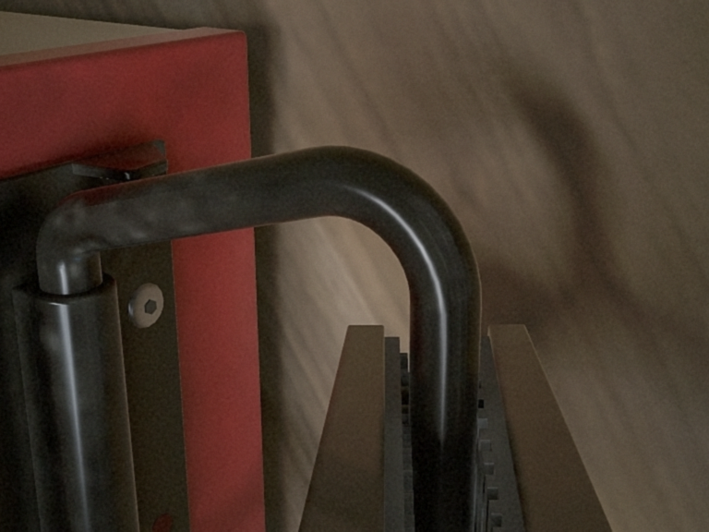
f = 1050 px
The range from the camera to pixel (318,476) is 10.8 cm.
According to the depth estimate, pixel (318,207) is 11.5 cm from the camera.
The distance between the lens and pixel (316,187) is 11.4 cm.
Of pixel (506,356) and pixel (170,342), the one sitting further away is pixel (170,342).
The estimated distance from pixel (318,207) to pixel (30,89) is 4.6 cm.
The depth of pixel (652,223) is 14.8 cm.
